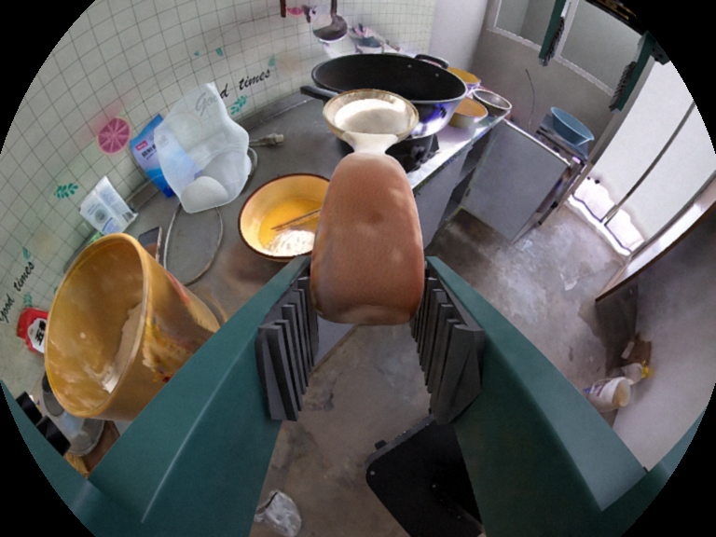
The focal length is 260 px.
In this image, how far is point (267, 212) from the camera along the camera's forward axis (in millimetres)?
458

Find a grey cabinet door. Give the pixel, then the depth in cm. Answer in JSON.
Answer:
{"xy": [504, 200], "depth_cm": 116.6}

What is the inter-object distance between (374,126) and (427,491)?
87.9 centimetres

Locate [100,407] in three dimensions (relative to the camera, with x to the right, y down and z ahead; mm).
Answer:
(-252, 136, 135)

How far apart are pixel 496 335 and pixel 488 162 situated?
1.343m

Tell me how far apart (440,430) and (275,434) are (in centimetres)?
79.8

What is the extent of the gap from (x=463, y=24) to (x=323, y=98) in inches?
64.34

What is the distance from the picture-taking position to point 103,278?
0.271 metres

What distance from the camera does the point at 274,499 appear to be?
759mm

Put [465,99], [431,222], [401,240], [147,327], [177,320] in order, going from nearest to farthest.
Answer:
[401,240] → [147,327] → [177,320] → [465,99] → [431,222]

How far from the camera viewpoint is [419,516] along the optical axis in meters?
0.504

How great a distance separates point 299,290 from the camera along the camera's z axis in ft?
0.178

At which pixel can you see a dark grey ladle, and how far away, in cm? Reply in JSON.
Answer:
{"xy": [335, 26], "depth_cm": 54.2}

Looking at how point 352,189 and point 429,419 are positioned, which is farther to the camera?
point 429,419

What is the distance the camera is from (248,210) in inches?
16.72

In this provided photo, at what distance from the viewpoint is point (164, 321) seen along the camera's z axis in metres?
0.221

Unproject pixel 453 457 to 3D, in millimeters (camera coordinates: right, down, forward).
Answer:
(288, 569, 599)

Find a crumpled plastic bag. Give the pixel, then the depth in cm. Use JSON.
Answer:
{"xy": [279, 516], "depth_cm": 71.1}

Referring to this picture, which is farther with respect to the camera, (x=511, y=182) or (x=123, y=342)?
(x=511, y=182)

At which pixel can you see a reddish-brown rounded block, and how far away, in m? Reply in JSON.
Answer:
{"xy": [357, 268], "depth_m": 0.058}

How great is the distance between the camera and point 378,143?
17.6 cm
